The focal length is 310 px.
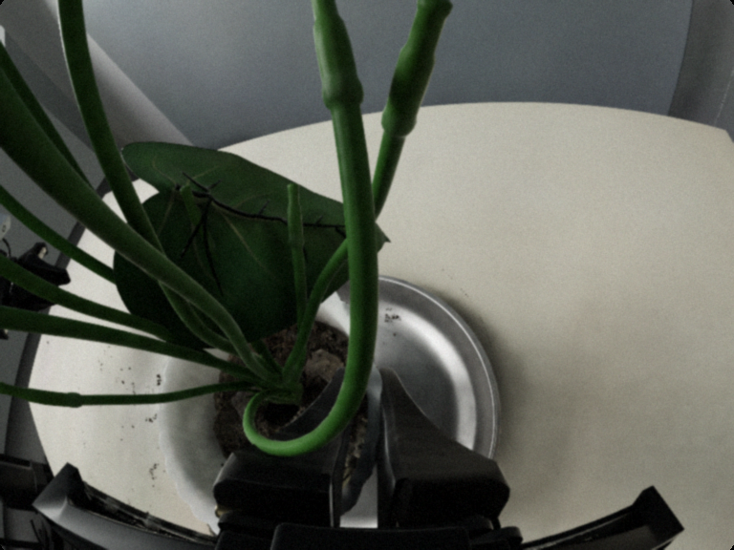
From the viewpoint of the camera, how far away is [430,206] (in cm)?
25.1

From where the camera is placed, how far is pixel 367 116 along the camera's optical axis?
1.132 feet

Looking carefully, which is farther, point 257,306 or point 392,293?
point 392,293

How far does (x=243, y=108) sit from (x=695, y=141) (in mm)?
991

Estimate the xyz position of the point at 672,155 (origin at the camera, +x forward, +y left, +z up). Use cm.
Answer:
(18.0, -28.9, 11.3)

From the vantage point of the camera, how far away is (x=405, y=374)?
0.195 metres

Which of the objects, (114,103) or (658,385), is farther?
(114,103)

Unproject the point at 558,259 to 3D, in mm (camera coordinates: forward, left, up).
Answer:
(192, -134, 11)

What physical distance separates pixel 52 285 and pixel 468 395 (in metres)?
0.191

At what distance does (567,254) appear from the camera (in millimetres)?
191

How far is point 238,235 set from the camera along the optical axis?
8.6cm

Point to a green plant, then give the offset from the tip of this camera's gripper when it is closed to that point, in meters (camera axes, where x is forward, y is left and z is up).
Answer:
(243, 245), offset (-0.032, 0.035, 0.053)

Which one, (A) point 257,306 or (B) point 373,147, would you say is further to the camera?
(B) point 373,147

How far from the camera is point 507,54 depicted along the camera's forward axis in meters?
0.460

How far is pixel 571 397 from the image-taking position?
151mm

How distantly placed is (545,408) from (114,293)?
1.938 feet

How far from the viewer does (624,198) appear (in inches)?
7.39

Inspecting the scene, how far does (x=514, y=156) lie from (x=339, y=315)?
0.735 ft
